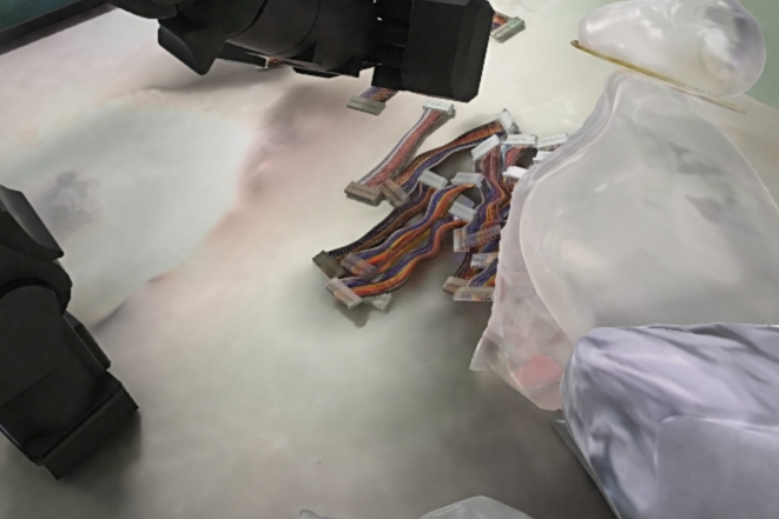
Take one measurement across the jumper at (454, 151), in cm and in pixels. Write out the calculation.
True size ≈ 10.4 cm
Edges: (385, 196), (511, 115)
Apparent size = sqrt((511 - 385)^2 + (196 - 115)^2) = 150 px
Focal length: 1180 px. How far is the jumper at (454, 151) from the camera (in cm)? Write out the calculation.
Distance = focal length * true size / apparent size = 1180 * 10.4 / 150 = 81.8 cm
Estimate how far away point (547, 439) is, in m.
0.634
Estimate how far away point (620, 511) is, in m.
0.567
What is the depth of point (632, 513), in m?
0.561
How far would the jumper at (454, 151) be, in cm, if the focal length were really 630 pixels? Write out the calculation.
Distance = focal length * true size / apparent size = 630 * 10.4 / 150 = 43.7 cm
